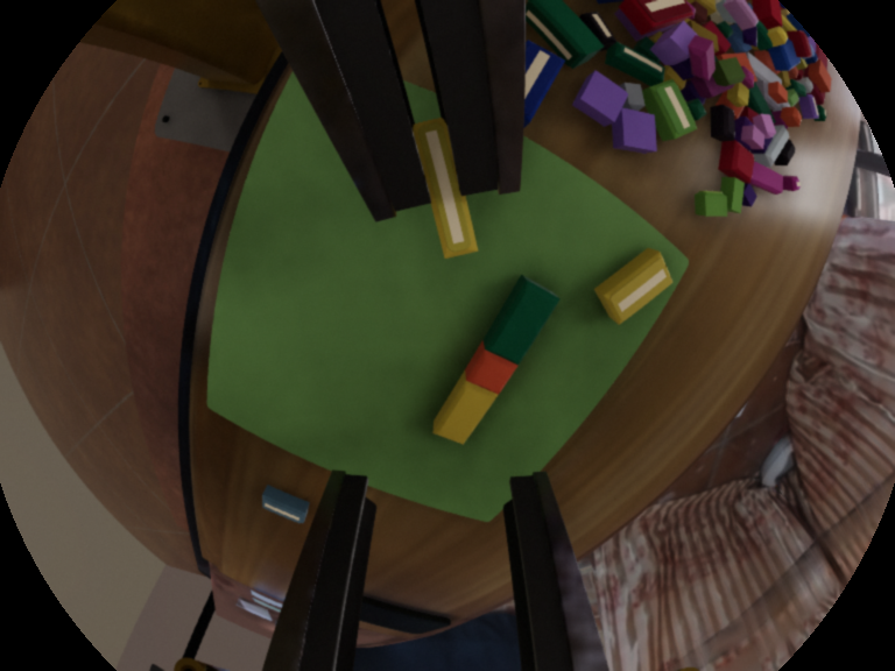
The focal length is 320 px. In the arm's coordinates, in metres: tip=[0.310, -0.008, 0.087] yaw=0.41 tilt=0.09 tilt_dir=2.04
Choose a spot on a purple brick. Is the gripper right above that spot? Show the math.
Purple brick: pixel (597, 100)
Going straight down, the gripper lands at: (442, 403)
Error right in the picture ≈ 0.059 m
Error up in the picture ≈ 0.133 m
Picture right, in the arm's axes = (cos(yaw), sin(yaw)) = (cos(0.41), sin(0.41)) = (0.917, 0.399)
Picture up, in the arm's axes = (-sin(yaw), cos(yaw)) = (-0.399, 0.917)
Move = error right × picture right + error up × picture up = 0.059 × (0.917, 0.399) + 0.133 × (-0.399, 0.917) = (0.001, 0.146) m
Target = tip + move = (0.310, -0.008) + (0.001, 0.146) = (0.311, 0.138) m
Length of the move = √(0.001² + 0.146²) = 0.146 m
Lined up (within 0.02 m)? 0.146 ≥ 0.02, so no
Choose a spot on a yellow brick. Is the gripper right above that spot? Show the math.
Yellow brick: pixel (650, 273)
Going straight down, the gripper lands at: (442, 403)
Error right in the picture ≈ 0.085 m
Error up in the picture ≈ 0.067 m
Picture right, in the arm's axes = (cos(yaw), sin(yaw)) = (cos(0.41), sin(0.41)) = (0.917, 0.399)
Picture up, in the arm's axes = (-sin(yaw), cos(yaw)) = (-0.399, 0.917)
Move = error right × picture right + error up × picture up = 0.085 × (0.917, 0.399) + 0.067 × (-0.399, 0.917) = (0.051, 0.095) m
Target = tip + move = (0.310, -0.008) + (0.051, 0.095) = (0.361, 0.087) m
Length of the move = √(0.051² + 0.095²) = 0.108 m
Lined up (within 0.02 m)? 0.108 ≥ 0.02, so no
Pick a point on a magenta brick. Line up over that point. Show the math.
Magenta brick: pixel (770, 185)
Going straight down, the gripper lands at: (442, 403)
Error right in the picture ≈ 0.170 m
Error up in the picture ≈ 0.121 m
Picture right, in the arm's axes = (cos(yaw), sin(yaw)) = (cos(0.41), sin(0.41)) = (0.917, 0.399)
Picture up, in the arm's axes = (-sin(yaw), cos(yaw)) = (-0.399, 0.917)
Move = error right × picture right + error up × picture up = 0.170 × (0.917, 0.399) + 0.121 × (-0.399, 0.917) = (0.108, 0.179) m
Target = tip + move = (0.310, -0.008) + (0.108, 0.179) = (0.418, 0.171) m
Length of the move = √(0.108² + 0.179²) = 0.209 m
Lined up already (within 0.02 m)? 0.209 ≥ 0.02, so no
